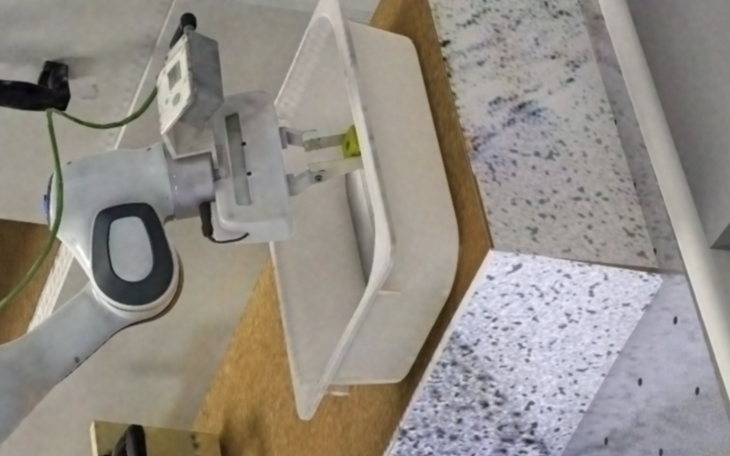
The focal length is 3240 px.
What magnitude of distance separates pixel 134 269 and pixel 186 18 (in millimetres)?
282

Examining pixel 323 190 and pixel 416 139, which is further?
pixel 323 190

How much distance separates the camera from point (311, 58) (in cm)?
365.0

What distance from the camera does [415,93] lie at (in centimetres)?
351.7

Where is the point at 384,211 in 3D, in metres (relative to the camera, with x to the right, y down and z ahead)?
(0.020, -0.017, 3.333)

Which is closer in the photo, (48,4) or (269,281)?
(48,4)

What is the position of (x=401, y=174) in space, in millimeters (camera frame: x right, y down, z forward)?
(38, -57, 3419)

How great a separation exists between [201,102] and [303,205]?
0.311m

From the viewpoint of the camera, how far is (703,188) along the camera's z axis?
3305mm

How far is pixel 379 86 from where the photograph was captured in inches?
137.79

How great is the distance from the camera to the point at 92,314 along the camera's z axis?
3.571 m

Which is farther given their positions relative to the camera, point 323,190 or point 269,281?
point 269,281

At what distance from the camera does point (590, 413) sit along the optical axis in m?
3.504

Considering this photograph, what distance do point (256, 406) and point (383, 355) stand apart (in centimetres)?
54.6

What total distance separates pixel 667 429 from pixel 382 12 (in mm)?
651

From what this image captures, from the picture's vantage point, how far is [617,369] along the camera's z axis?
3449 millimetres

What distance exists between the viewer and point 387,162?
11.226 ft
